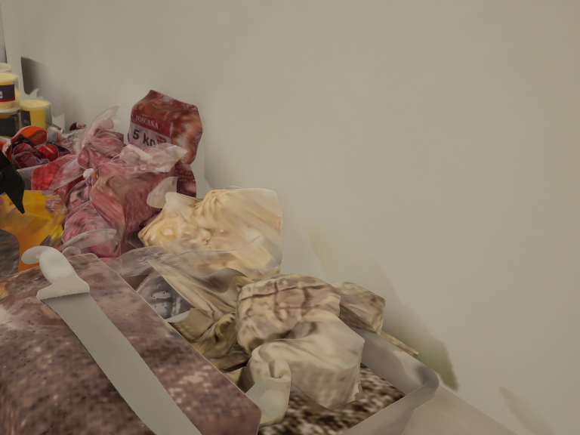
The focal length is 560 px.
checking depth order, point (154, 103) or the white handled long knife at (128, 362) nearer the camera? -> the white handled long knife at (128, 362)
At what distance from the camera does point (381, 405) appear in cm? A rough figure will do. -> 73 cm
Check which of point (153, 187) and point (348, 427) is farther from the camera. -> point (153, 187)
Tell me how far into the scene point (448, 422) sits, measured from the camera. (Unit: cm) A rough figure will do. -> 83 cm
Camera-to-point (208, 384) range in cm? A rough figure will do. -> 56 cm
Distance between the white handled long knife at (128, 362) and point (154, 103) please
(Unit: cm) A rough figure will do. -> 91 cm
